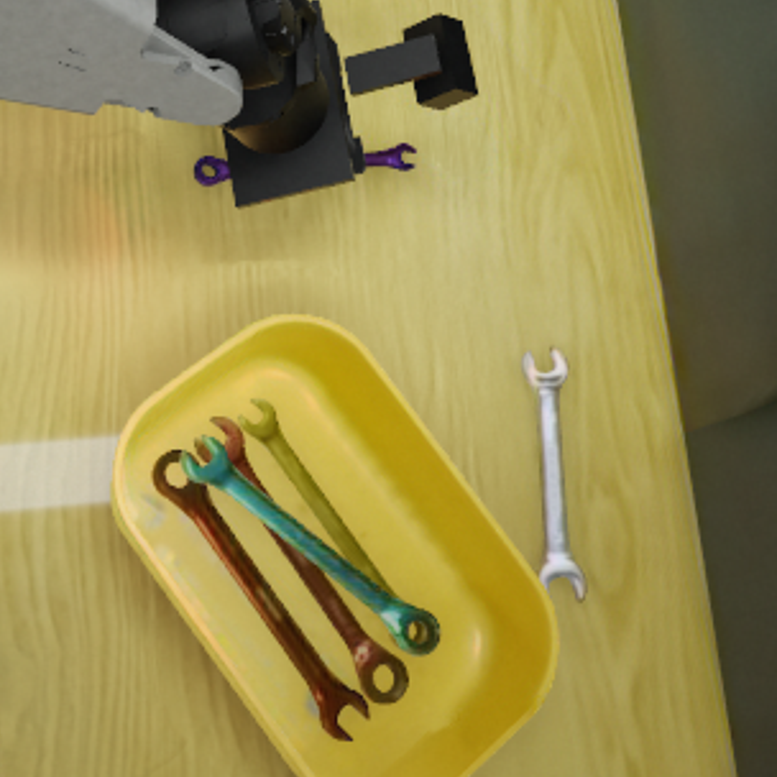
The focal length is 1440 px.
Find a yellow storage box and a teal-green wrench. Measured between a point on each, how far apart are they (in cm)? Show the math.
Yellow storage box: pixel (438, 752), depth ≈ 76.0 cm
Teal-green wrench: pixel (392, 614), depth ≈ 79.2 cm
Difference across the image ≈ 6.7 cm
Depth difference = 79.2 - 76.0 = 3.2 cm
Total distance = √(difference across the image² + depth difference²) = √(6.7² + 3.2²) = 7.4 cm
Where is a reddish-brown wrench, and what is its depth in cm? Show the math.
Location: (190, 502)
Edge pixels: (163, 455), (341, 710)
Size in the image = √((341 - 163)² + (710 - 455)²) = 311 px
Real size ≈ 16.7 cm
Depth = focal length · real size / size in the image = 1440 · 16.7 / 311 = 77.3 cm
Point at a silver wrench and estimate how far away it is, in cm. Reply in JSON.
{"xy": [553, 476], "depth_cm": 85.5}
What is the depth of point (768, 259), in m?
0.798
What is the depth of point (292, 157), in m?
0.760
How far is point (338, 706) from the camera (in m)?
0.778
